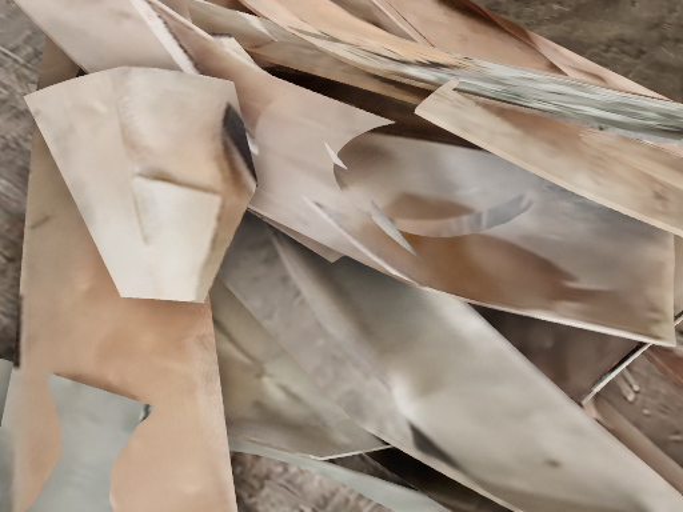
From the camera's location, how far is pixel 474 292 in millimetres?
302

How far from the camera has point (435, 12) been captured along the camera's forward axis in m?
0.467

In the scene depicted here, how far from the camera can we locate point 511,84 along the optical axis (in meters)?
0.349

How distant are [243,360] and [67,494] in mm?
100

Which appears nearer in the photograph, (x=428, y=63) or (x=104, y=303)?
(x=104, y=303)

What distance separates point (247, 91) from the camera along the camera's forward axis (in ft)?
1.123

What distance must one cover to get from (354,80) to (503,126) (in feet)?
0.297

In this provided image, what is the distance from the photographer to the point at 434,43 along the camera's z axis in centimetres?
44.9

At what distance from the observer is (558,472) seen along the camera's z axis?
27.6 centimetres

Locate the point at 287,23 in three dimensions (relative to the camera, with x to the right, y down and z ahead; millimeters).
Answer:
(-36, -157, 401)

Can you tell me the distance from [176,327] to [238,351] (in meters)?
0.034

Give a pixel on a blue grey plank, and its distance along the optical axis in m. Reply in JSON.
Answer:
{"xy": [86, 466], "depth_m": 0.280}

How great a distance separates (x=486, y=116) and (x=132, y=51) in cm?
20.3

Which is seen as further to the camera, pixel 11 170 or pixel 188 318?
pixel 11 170

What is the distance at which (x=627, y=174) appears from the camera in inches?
12.43

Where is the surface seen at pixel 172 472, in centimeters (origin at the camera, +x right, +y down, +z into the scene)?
(-7.9, 10.2, 27.9)

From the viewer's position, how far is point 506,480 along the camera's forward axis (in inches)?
10.75
